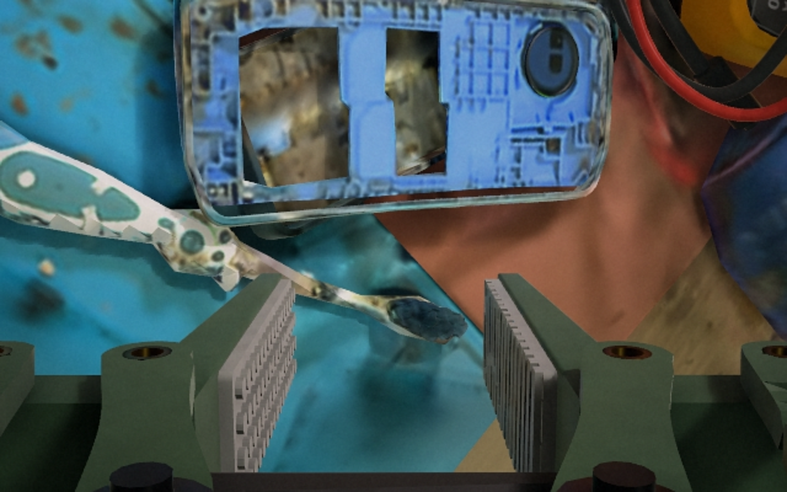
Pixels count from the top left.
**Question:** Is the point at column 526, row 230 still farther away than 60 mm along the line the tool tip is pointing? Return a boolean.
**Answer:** true

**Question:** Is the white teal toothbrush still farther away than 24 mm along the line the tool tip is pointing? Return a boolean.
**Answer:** false

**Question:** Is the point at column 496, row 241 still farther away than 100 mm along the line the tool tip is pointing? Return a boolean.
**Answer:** false

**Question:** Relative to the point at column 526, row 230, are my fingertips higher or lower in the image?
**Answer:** lower

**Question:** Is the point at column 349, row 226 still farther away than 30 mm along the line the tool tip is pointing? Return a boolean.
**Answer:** true

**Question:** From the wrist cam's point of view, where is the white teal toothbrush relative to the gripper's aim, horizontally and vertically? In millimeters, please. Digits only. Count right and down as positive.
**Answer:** (-82, -31)

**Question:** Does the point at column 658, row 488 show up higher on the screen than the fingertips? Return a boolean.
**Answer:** false

